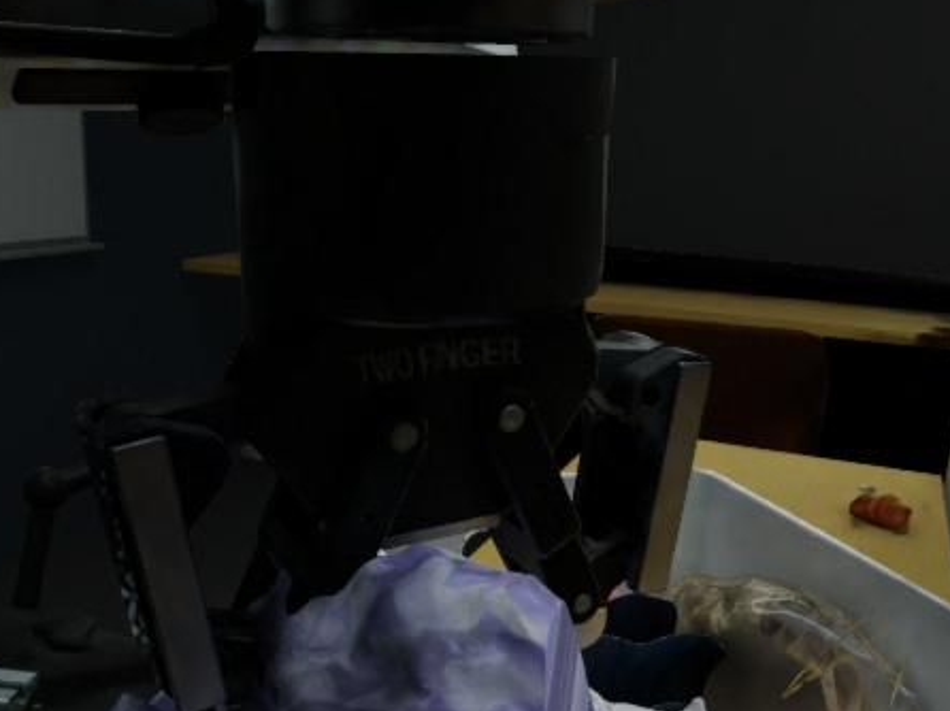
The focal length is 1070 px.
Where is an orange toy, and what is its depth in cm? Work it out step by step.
Pixel: (882, 516)
Edge pixels: (854, 498), (907, 521)
Size in the image = √((907 − 854)² + (521 − 498)²) = 58 px
Actual size ≈ 6.1 cm
Distance = focal length × actual size ÷ size in the image = 1070 × 6.1 ÷ 58 = 112.5 cm
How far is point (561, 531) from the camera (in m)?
0.241
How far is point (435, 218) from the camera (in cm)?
18.3
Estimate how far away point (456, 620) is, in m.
0.203
